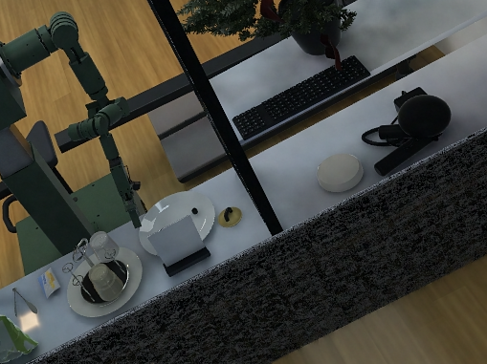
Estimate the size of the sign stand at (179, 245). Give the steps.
True span ≈ 14.4 cm
Edge pixels: (159, 256), (199, 235)
Span in pixels = √((199 − 159)² + (256 − 235)²) = 45 px
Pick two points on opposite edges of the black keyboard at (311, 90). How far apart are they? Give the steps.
True span ≈ 39.5 cm
Edge pixels: (238, 129), (362, 64)
Span in pixels = √((362 − 238)² + (129 − 64)²) = 140 px
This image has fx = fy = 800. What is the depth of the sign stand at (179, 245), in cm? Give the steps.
Depth = focal length × true span ÷ span in pixels = 800 × 14.4 ÷ 45 = 256.0 cm
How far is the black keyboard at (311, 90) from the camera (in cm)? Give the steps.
Depth = focal length × true span ÷ span in pixels = 800 × 39.5 ÷ 140 = 225.7 cm
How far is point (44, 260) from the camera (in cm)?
332.4
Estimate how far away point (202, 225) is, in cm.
266.7
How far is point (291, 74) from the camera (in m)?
2.392
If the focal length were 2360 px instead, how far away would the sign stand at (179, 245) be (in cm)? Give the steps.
Depth = focal length × true span ÷ span in pixels = 2360 × 14.4 ÷ 45 = 755.2 cm
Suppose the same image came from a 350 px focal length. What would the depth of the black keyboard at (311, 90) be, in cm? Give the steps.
Depth = focal length × true span ÷ span in pixels = 350 × 39.5 ÷ 140 = 98.8 cm
